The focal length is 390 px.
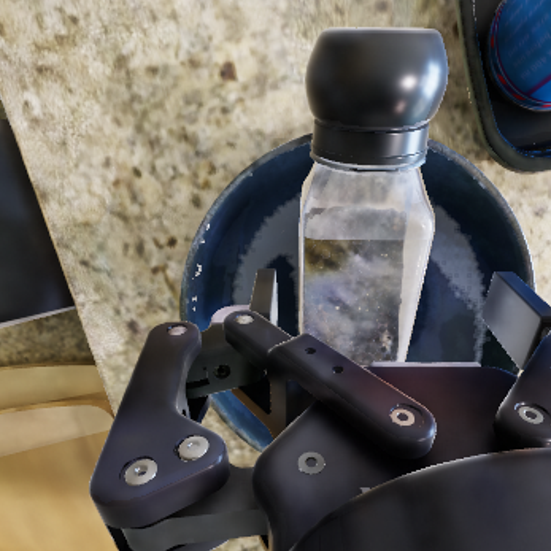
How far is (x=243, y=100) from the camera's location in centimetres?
26.5

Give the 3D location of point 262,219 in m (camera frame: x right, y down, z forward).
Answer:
(-0.004, -0.026, 0.240)

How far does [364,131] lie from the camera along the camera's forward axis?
0.15 metres

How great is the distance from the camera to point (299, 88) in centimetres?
26.1

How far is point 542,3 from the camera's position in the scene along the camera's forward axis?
19.1 cm

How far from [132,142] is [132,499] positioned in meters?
0.25

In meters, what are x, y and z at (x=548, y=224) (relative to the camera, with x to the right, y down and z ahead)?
(0.180, -0.027, 0.247)

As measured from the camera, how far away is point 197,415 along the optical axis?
0.354ft

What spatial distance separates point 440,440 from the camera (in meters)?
0.07

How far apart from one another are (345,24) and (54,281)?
0.27m

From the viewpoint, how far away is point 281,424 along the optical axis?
9.9 cm

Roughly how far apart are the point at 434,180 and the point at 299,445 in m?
0.18

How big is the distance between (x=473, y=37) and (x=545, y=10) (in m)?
0.03

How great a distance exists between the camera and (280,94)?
0.26 metres

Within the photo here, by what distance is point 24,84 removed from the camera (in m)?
0.28

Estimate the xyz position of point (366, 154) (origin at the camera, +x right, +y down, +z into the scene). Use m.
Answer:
(0.035, -0.039, 0.148)
